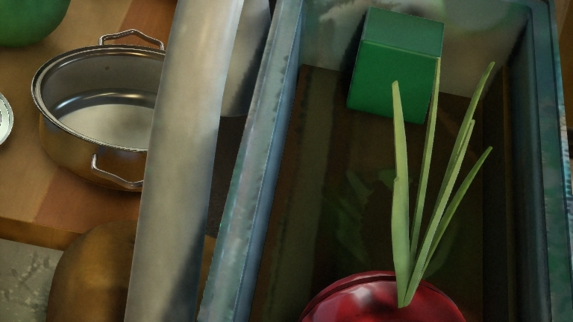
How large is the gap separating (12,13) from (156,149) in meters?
0.348

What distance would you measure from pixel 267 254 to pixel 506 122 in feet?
0.366

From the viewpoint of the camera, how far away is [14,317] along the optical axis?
73.3cm

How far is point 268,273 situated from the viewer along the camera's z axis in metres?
0.482

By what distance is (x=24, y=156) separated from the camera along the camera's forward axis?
2.444 ft

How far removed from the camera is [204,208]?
19.04 inches

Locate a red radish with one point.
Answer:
(362, 302)

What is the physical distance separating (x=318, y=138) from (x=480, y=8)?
0.083 meters

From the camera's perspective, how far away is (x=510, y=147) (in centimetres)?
53.6

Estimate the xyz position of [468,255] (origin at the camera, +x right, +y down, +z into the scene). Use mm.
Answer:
(59, 31, 509)

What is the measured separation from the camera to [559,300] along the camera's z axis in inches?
16.78

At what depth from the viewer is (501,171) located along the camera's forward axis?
0.527 m

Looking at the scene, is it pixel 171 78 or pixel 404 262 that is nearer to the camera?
pixel 404 262

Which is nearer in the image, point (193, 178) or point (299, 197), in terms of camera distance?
point (193, 178)

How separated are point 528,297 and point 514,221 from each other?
0.050m

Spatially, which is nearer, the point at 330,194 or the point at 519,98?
the point at 330,194

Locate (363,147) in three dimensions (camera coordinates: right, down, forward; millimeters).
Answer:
(27, -5, 553)

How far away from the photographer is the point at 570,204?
0.465 metres
